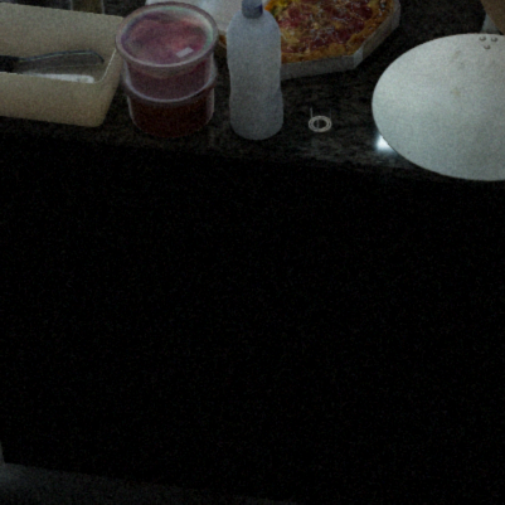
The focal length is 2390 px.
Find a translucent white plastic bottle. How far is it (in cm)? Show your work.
Location: (260, 43)
Opposite edges: (230, 75), (279, 73)
Size in pixels = √((279 − 230)² + (75 − 73)²) = 49 px
Real size ≈ 7.4 cm
Depth = focal length × real size ÷ size in pixels = 2390 × 7.4 ÷ 49 = 360.9 cm
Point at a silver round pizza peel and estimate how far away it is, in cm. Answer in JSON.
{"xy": [457, 122], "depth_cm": 374.7}
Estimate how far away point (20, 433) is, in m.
4.258
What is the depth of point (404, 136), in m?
3.723
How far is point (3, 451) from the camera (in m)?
4.300
